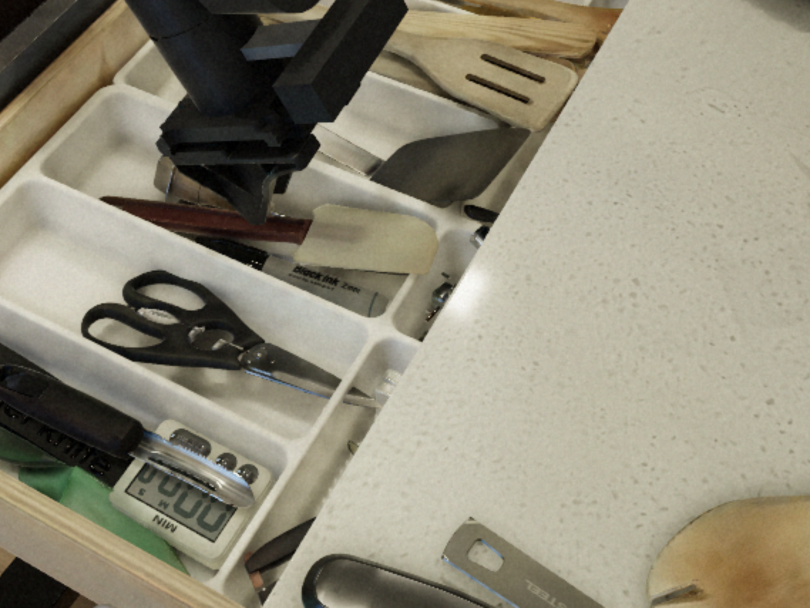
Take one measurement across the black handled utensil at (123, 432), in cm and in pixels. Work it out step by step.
True size ≈ 2.4 cm
Edges: (112, 455), (131, 417)
Size in the image = √((131 − 112)² + (455 − 417)²) = 42 px
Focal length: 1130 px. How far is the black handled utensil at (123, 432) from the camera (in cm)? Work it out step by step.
Depth = focal length × true size ÷ size in the image = 1130 × 2.4 ÷ 42 = 64.6 cm
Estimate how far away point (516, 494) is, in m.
0.489
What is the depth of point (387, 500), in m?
0.489
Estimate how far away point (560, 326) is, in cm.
54.3
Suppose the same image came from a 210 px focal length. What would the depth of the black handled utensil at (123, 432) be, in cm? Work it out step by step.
Depth = focal length × true size ÷ size in the image = 210 × 2.4 ÷ 42 = 12.0 cm
